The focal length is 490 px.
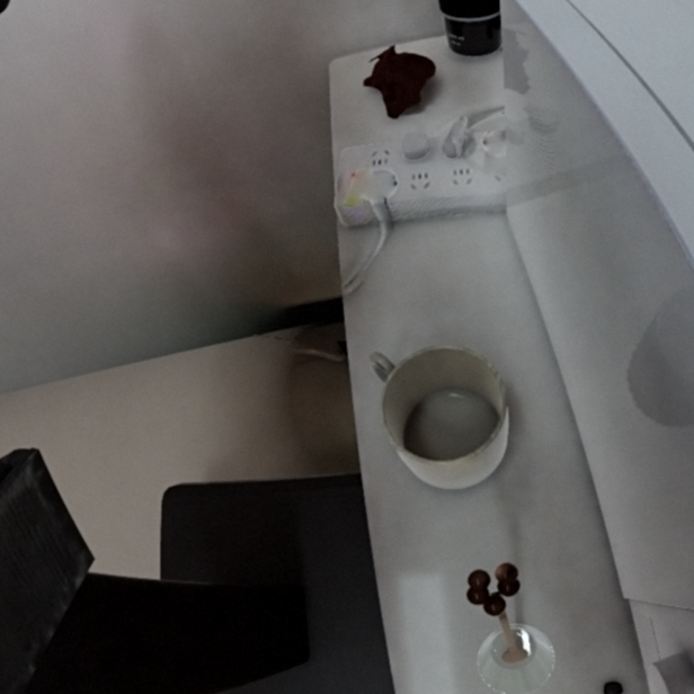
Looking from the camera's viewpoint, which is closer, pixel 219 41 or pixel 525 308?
pixel 525 308

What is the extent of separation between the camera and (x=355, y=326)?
45.5 centimetres

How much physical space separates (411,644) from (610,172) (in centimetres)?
33.8

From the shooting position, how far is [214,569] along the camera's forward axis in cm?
88.6

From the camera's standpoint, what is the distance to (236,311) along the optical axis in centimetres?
129.6

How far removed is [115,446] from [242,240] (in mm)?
787

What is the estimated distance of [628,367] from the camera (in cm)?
21.2

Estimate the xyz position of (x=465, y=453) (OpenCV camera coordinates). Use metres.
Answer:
(0.091, 0.084, 0.370)

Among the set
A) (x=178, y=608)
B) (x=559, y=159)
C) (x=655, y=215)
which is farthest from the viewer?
(x=178, y=608)

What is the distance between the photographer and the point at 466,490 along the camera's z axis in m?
0.362

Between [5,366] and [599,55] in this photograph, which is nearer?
[599,55]

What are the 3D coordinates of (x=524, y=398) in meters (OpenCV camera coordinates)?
(0.143, 0.043, 0.381)

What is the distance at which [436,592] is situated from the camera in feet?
1.099

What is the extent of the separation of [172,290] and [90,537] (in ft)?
2.558

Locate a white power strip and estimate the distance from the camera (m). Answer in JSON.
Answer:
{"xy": [433, 161], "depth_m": 0.478}

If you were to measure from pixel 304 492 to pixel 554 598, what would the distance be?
64.9 centimetres

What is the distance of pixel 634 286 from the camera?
18.3cm

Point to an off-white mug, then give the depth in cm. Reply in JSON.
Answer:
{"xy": [439, 396], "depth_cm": 39.6}

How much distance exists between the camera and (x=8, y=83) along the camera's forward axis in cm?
62.8
